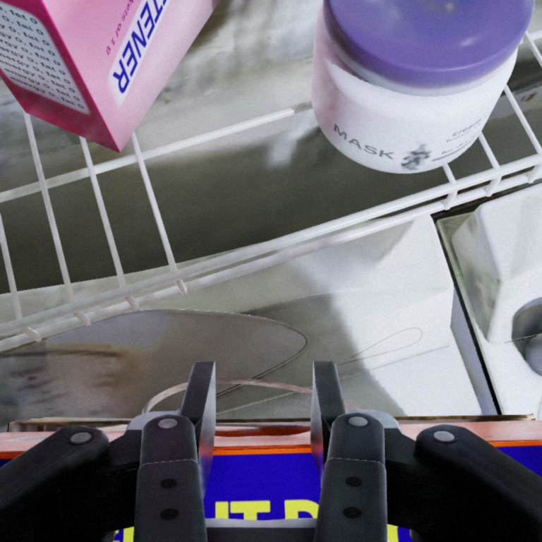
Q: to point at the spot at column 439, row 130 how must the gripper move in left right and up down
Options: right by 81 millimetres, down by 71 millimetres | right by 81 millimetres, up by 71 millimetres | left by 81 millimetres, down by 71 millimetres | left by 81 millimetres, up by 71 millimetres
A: right by 81 millimetres, up by 71 millimetres
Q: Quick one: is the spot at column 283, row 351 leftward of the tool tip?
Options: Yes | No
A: No
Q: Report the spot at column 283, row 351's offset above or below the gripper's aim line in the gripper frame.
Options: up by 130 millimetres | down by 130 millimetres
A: down by 130 millimetres
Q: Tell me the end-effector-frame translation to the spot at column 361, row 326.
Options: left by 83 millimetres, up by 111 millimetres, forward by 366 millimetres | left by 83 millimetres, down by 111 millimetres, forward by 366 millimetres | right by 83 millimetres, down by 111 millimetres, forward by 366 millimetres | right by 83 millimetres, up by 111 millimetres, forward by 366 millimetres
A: right by 83 millimetres, down by 111 millimetres, forward by 366 millimetres
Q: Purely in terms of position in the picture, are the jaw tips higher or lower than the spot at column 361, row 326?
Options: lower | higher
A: lower
